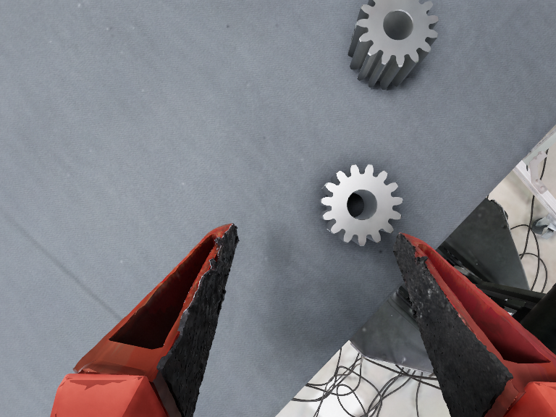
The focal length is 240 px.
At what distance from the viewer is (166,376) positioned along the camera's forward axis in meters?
0.049

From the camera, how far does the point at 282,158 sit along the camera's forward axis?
0.491 ft

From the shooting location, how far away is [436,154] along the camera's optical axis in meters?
0.139

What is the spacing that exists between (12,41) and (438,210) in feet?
0.919

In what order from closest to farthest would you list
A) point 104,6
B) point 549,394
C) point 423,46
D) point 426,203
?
point 549,394
point 423,46
point 426,203
point 104,6

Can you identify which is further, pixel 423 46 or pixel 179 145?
pixel 179 145

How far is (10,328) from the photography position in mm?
168

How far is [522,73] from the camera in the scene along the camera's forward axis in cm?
13.3

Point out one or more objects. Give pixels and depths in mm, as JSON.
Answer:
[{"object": "silver gear", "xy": [384, 203], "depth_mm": 119}]

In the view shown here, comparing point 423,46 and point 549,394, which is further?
point 423,46

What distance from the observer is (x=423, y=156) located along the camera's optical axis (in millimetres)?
140

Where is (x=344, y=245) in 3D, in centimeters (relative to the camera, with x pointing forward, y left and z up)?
(14.6, -4.2, -2.2)

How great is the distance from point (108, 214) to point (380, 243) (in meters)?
0.168

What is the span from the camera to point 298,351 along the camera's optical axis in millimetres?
149

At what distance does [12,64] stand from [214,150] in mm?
133

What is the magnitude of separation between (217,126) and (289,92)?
0.049 metres

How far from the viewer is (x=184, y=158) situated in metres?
0.156

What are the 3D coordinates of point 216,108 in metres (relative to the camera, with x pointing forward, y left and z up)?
(0.154, 0.036, 0.061)
